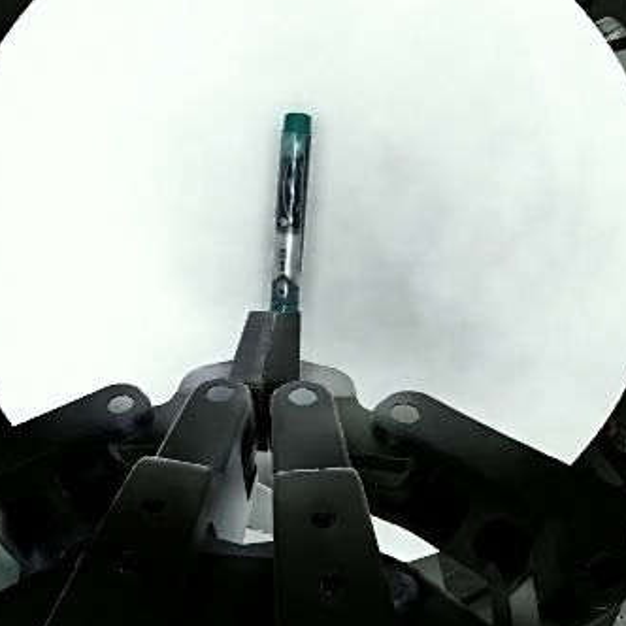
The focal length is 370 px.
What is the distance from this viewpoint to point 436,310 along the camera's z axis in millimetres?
209

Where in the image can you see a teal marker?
(293, 146)

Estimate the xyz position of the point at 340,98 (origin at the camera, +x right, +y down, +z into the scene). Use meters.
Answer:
(0.014, -0.106, 0.161)

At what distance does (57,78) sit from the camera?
0.149 metres

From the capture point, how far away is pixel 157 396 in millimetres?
240

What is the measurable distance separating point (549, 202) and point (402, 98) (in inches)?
4.28

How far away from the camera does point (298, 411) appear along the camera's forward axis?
0.064 m

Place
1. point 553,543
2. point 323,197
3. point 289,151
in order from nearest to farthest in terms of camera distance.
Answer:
1. point 553,543
2. point 289,151
3. point 323,197

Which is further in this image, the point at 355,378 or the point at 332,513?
the point at 355,378

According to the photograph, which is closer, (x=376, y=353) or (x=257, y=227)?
(x=257, y=227)

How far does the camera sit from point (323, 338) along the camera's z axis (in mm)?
217

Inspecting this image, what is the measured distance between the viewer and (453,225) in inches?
7.39

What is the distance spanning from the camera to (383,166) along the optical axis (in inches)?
6.90

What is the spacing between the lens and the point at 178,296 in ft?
0.680

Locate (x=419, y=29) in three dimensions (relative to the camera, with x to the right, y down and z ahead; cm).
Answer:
(5.7, -14.3, 14.3)

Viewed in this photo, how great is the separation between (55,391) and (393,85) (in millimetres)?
324

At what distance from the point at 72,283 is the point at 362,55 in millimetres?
223
